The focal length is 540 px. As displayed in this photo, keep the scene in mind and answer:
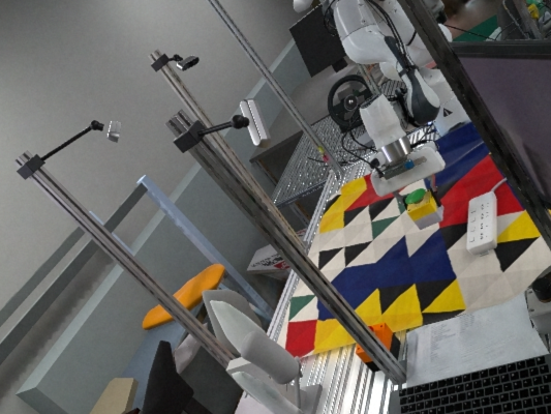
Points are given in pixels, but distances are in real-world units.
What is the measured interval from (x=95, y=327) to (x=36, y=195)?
0.734 metres

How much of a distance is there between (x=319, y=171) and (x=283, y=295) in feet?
3.277

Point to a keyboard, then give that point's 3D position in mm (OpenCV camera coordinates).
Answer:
(525, 390), at (445, 326, 950)

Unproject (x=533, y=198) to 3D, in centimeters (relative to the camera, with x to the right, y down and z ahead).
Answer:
(48.5, -1.6, 101.3)

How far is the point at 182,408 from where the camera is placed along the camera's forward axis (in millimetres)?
2134

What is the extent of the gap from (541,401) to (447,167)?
3.293 ft

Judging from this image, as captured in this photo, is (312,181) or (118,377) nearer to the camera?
(118,377)

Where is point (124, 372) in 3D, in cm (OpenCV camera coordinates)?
(-68.6, 74.9, 245.8)

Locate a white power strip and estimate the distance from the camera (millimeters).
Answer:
(483,239), 1345 millimeters

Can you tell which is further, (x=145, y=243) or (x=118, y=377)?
(x=145, y=243)

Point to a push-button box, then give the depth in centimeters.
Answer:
(424, 204), 143.1 centimeters

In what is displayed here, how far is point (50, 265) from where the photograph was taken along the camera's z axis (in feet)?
8.121

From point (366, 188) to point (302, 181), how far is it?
721 mm

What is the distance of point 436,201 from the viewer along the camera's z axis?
144.6 centimetres

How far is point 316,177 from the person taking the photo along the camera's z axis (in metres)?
2.675

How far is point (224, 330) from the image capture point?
1.278m

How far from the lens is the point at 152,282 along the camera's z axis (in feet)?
4.560

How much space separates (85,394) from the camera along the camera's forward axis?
7.523 ft

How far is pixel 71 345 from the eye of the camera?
7.652 feet

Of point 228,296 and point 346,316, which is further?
point 228,296
